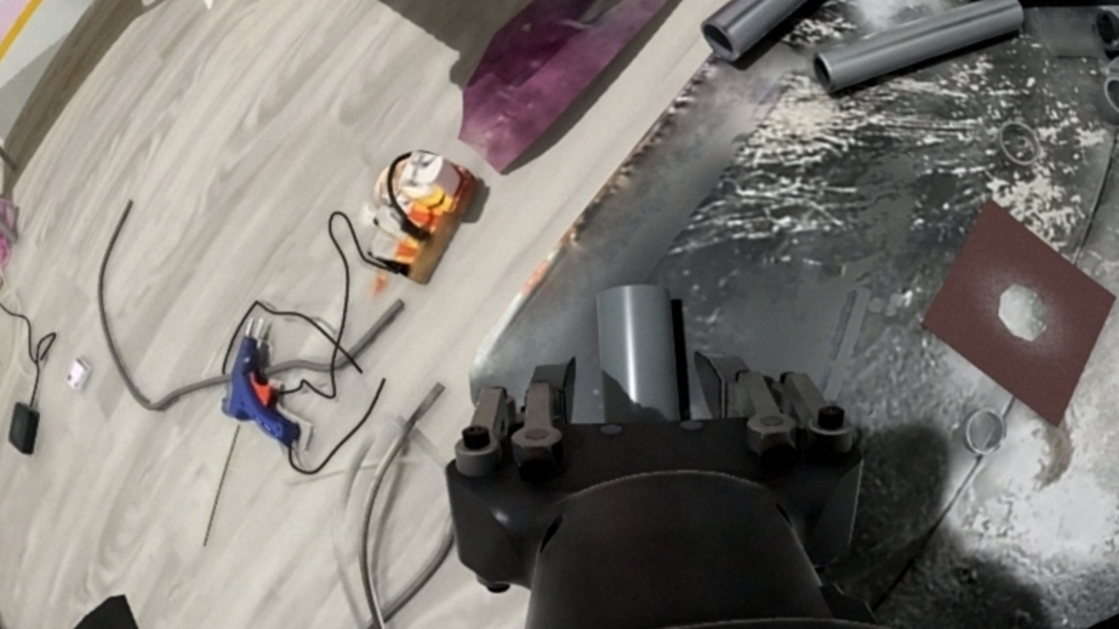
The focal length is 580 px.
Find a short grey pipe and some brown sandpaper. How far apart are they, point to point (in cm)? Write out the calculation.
Short grey pipe: at (645, 372), depth: about 23.4 cm
Brown sandpaper: at (972, 283), depth: about 24.6 cm
Offset across the image: about 16.5 cm
Depth offset = 24.6 - 23.4 = 1.2 cm
Distance = sqrt(offset across the image^2 + depth offset^2) = sqrt(16.5^2 + 1.2^2) = 16.5 cm
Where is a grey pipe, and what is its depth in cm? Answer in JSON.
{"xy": [778, 2], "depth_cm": 28.4}
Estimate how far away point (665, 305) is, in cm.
24.9
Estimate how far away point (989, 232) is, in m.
0.249
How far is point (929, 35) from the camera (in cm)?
26.7
